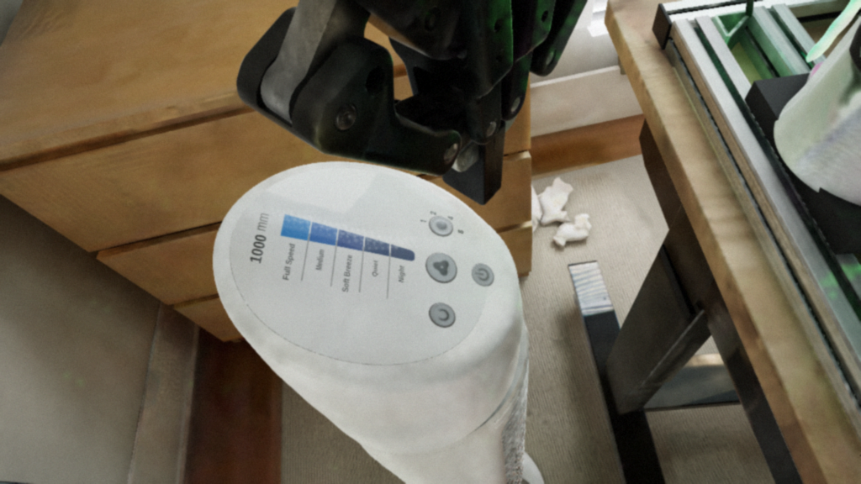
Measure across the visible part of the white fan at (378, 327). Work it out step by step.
True size ≈ 12.2 cm
Opposite edges: (248, 341), (522, 313)
Size in the image = √((522 - 248)² + (341 - 313)²) = 275 px
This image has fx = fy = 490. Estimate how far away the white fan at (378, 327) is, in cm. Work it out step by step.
Distance from the camera = focal length × true size / size in the image = 490 × 12.2 / 275 = 21.7 cm
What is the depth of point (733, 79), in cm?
46.9
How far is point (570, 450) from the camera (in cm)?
104.7
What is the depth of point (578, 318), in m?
1.200
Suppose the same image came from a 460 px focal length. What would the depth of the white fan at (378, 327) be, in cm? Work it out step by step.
Distance from the camera = focal length × true size / size in the image = 460 × 12.2 / 275 = 20.4 cm
